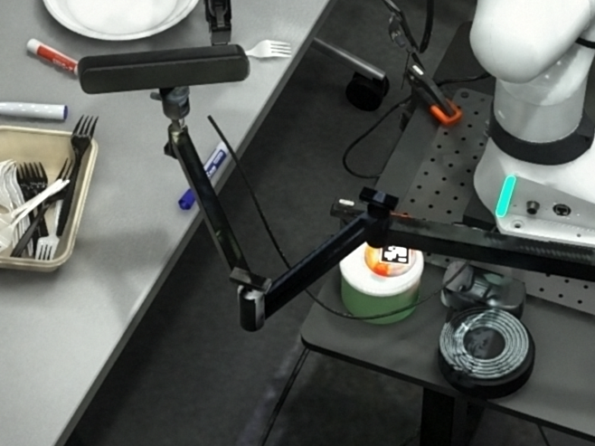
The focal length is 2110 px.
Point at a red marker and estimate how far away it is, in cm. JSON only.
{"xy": [46, 52], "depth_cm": 288.2}
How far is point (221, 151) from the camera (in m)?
2.784
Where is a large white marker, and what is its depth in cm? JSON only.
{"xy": [38, 113], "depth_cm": 281.4}
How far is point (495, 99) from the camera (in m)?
2.588
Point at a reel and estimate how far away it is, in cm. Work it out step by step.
Location: (495, 354)
Endpoints: (438, 347), (535, 358)
Size in pixels = sqrt((535 - 438)**2 + (358 - 347)**2) = 98 px
True size ~ 11.9 cm
Depth = focal length * true size / size in pixels = 2110 * 11.9 / 98 = 256.2 cm
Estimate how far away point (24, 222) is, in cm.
270.6
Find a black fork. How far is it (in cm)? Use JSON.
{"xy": [79, 147], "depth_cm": 273.3}
